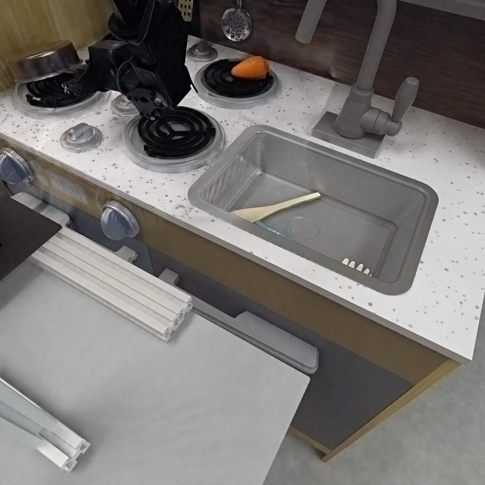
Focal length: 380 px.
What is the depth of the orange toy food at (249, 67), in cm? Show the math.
True span ~ 5.4 cm
Edges: (233, 67), (268, 67)
Span in pixels = 268 - 233 = 35 px
Depth = focal length * true span / span in pixels = 380 * 5.4 / 35 = 58.6 cm
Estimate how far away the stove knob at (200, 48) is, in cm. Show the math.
True span ~ 3.5 cm
Edges: (191, 48), (211, 48)
Span in pixels = 211 - 191 = 20 px
Depth = focal length * true span / span in pixels = 380 * 3.5 / 20 = 66.5 cm
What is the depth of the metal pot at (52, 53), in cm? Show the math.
True span ~ 8.8 cm
Edges: (10, 68), (77, 54)
Span in pixels = sqrt((77 - 10)**2 + (68 - 54)**2) = 68 px
Depth = focal length * true span / span in pixels = 380 * 8.8 / 68 = 49.2 cm
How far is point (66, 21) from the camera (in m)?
0.60
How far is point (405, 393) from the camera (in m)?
0.44
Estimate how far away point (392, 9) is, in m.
0.40
